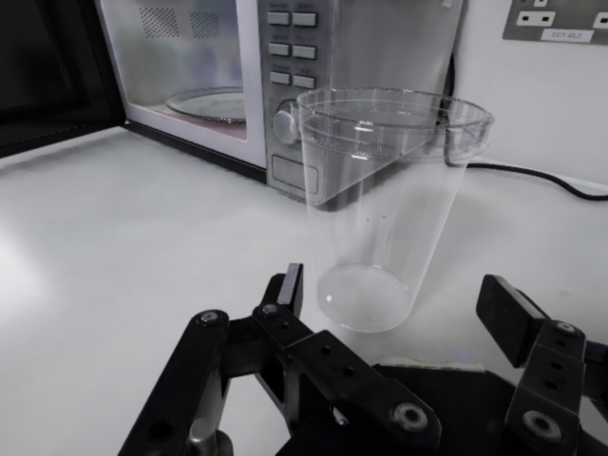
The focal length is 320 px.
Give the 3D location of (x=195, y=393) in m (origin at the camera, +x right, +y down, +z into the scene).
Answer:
(-0.025, 0.039, 0.077)

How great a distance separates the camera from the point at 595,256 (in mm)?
275

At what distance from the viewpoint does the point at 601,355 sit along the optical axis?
9.7 centimetres

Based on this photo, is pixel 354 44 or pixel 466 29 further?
pixel 466 29

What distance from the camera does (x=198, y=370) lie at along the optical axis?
0.276 feet

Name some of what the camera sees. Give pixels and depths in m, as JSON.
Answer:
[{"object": "turntable plate", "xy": [203, 99], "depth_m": 0.570}, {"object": "clear plastic container", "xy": [351, 161], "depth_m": 0.140}]

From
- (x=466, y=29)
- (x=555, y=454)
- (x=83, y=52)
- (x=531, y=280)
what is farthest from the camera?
(x=83, y=52)

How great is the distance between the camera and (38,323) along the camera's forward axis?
0.708 feet

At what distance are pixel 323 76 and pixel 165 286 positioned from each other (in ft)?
0.66

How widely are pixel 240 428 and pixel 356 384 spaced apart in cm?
11.3

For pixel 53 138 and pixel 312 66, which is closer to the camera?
pixel 312 66

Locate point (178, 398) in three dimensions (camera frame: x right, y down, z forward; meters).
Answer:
(-0.029, 0.039, 0.076)

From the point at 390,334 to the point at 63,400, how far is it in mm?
181

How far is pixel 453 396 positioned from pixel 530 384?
0.02m

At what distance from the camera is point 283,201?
0.36m

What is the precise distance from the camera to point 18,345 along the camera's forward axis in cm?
20.2

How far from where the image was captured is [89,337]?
8.10 inches

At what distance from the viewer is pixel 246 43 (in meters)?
0.32
